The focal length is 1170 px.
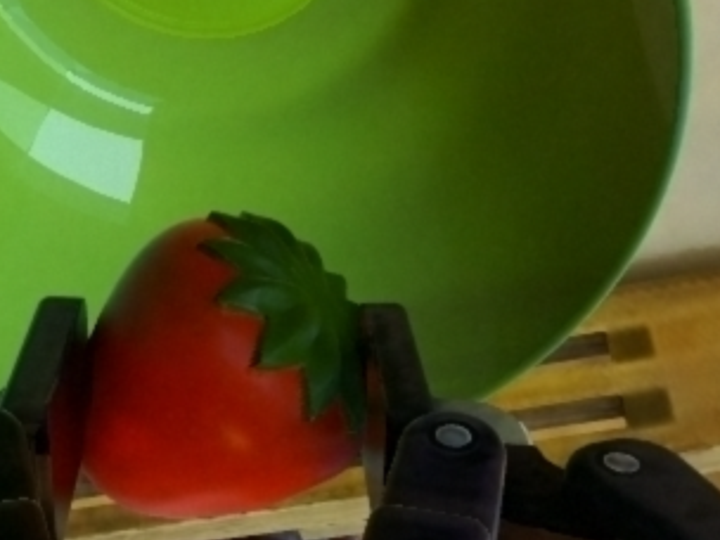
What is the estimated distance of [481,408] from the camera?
15.7 cm

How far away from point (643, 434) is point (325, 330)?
4.89 inches

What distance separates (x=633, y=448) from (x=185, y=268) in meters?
0.06

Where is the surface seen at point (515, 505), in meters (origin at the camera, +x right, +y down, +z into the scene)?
(0.018, 0.027, 0.138)

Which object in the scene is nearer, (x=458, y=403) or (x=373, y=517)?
(x=373, y=517)

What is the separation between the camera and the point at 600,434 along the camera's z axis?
269 millimetres

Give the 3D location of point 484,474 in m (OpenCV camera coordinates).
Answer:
(0.014, 0.023, 0.133)

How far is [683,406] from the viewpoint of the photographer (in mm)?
270

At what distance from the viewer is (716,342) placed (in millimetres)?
281

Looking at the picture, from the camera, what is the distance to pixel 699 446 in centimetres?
26.1

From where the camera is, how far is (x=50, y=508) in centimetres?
14.8

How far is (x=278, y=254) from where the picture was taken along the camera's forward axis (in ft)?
0.56

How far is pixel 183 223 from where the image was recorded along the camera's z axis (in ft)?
0.56

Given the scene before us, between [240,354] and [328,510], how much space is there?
0.13 metres

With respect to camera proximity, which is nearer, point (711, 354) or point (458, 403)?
point (458, 403)

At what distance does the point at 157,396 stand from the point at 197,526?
131 millimetres

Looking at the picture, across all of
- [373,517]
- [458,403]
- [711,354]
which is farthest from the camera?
[711,354]
